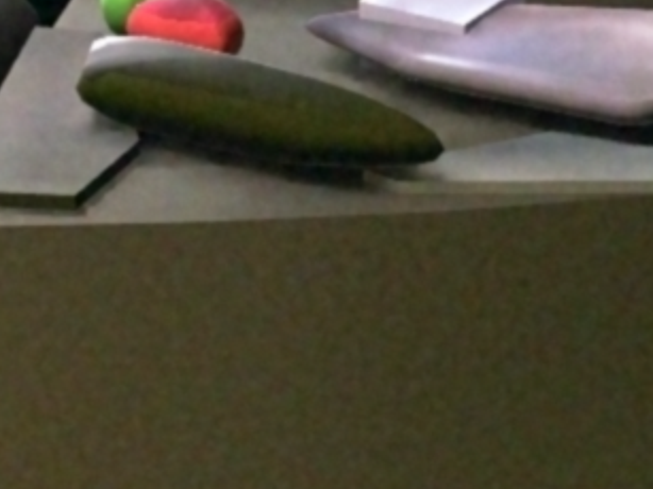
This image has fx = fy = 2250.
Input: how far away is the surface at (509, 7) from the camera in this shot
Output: Roughly 83.2 centimeters
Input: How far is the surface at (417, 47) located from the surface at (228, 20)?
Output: Roughly 7.8 centimeters
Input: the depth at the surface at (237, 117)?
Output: Roughly 70.7 centimeters
